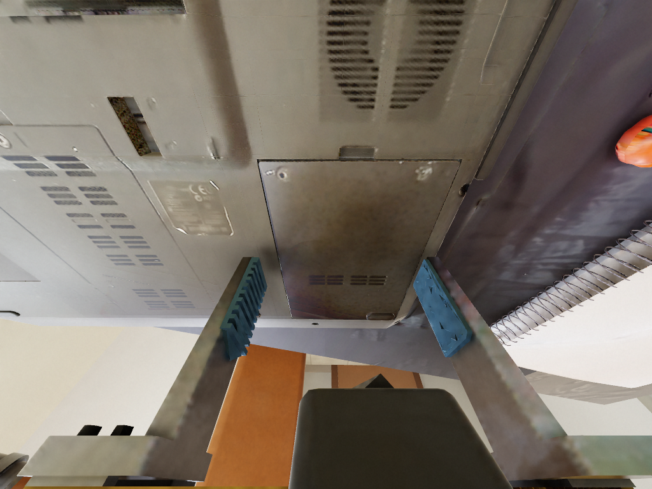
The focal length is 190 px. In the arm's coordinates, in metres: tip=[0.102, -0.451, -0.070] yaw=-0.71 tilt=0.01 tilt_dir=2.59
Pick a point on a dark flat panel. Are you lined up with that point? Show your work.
Dark flat panel: pixel (347, 211)
Where the gripper would land: (339, 261)
Error right in the picture ≈ 0.003 m
Error up in the picture ≈ 0.034 m
Picture right, in the arm's axes = (cos(yaw), sin(yaw)) = (cos(-0.71), sin(-0.71)) = (0.758, -0.652)
Picture up, in the arm's axes = (-sin(yaw), cos(yaw)) = (0.652, 0.758)
Move = error right × picture right + error up × picture up = 0.003 × (0.758, -0.652) + 0.034 × (0.652, 0.758) = (0.024, 0.024) m
Target = tip + move = (0.102, -0.451) + (0.024, 0.024) = (0.126, -0.427) m
Distance to move = √(0.024² + 0.024²) = 0.034 m
Lined up (within 0.02 m)? 0.034 ≥ 0.02, so no
